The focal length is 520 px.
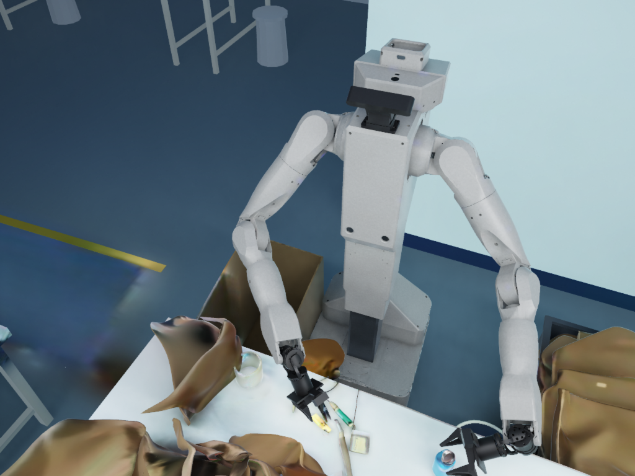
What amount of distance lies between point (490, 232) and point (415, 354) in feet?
3.23

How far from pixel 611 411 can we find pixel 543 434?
9.01 inches

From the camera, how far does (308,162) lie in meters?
1.65

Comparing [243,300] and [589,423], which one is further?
[243,300]

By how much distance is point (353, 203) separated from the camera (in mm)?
1638

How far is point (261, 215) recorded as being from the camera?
1.75 m

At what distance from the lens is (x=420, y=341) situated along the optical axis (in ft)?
7.81

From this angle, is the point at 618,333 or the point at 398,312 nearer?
the point at 618,333

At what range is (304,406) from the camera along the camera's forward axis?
5.155 feet

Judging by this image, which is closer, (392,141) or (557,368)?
(392,141)

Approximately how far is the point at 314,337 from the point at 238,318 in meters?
0.40

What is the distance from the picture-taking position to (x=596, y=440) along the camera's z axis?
5.455ft

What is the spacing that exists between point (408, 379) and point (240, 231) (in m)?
1.06

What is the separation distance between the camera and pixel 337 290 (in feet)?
8.01

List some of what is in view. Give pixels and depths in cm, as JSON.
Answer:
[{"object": "brown curved sheet", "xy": [192, 352], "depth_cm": 174.0}, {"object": "small block", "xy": [362, 447], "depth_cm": 157.3}, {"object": "hollow cream-white cylinder", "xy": [253, 380], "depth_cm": 169.9}]

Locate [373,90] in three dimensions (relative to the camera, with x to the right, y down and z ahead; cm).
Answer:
(14.5, -38.6, 137.0)

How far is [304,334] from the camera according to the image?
234.0 centimetres

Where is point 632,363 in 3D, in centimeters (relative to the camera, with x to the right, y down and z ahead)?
(113.6, 45.2, 188.8)
